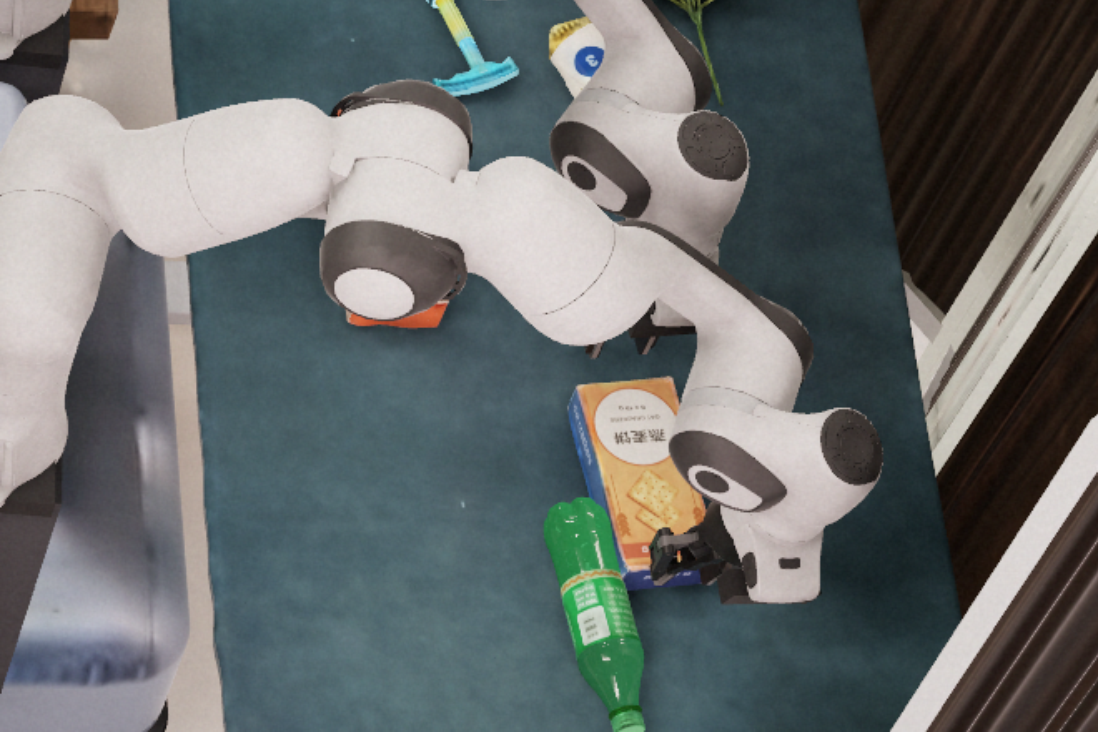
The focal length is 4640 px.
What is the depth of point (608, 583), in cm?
429.5
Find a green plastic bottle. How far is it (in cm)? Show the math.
Location: (621, 671)
Edge pixels: (565, 616), (628, 599)
Size in pixels = √((628 - 565)² + (616 - 599)²) = 65 px
True size ≈ 6.1 cm
Distance = focal length · true size / size in pixels = 4640 · 6.1 / 65 = 435.4 cm
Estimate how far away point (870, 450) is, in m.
4.044
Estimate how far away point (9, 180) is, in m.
3.968
